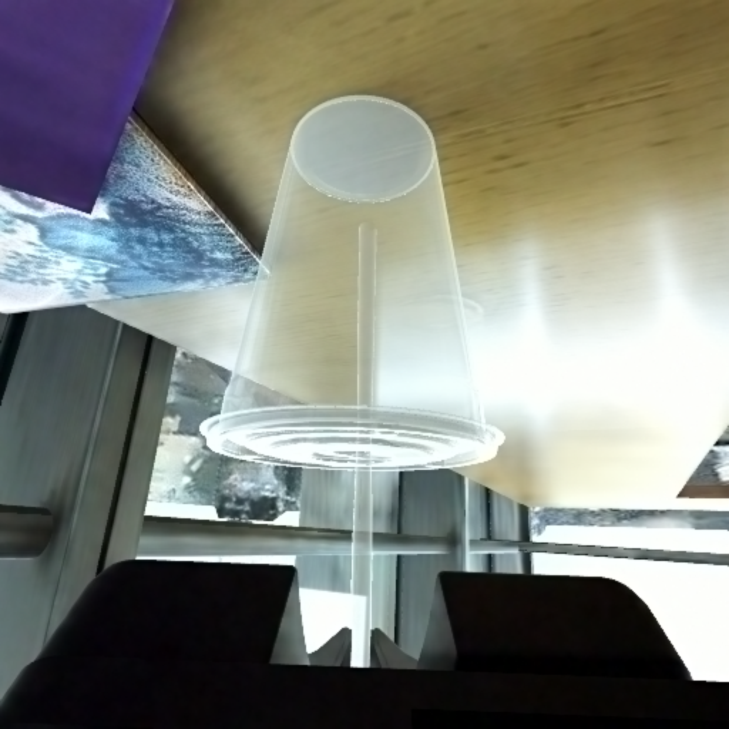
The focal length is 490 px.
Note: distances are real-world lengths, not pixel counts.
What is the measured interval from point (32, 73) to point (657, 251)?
28.0 centimetres

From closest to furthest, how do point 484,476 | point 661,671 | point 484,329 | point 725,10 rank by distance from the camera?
point 661,671, point 725,10, point 484,329, point 484,476

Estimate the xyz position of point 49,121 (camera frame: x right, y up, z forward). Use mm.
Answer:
(-109, 84, 168)

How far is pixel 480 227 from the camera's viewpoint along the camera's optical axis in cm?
24.6

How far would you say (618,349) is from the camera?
0.386m

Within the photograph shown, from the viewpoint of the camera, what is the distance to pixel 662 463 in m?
0.860

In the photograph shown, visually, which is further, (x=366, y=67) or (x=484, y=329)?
(x=484, y=329)

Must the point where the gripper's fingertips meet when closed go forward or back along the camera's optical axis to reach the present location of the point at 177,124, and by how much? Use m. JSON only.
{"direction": "forward", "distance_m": 0.047}

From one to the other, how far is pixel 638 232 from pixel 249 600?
0.860 ft

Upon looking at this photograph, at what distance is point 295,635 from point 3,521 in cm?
40.9

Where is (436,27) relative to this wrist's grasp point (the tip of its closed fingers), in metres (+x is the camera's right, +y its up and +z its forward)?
(0.023, 0.187, 0.005)

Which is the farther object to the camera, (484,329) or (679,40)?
(484,329)

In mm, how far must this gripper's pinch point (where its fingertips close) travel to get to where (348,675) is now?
124

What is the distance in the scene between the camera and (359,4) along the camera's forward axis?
5.75 inches

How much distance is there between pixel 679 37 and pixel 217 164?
0.174 meters

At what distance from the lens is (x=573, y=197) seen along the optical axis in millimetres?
221

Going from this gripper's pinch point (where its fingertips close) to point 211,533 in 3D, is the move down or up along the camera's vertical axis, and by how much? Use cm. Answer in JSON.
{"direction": "down", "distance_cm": 10.1}

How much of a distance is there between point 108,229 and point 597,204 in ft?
0.762

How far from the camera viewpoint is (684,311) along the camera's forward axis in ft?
1.047

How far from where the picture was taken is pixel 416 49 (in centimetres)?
15.8

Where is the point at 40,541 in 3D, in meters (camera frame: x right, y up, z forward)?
(-0.250, -0.137, 0.377)

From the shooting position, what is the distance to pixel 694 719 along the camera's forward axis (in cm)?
3.5

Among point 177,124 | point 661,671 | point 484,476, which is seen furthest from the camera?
point 484,476

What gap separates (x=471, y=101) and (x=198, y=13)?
0.310ft

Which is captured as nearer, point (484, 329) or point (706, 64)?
point (706, 64)

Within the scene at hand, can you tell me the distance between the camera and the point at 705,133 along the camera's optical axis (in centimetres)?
18.4

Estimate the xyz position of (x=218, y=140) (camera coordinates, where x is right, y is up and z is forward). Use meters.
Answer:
(-0.060, 0.092, 0.200)
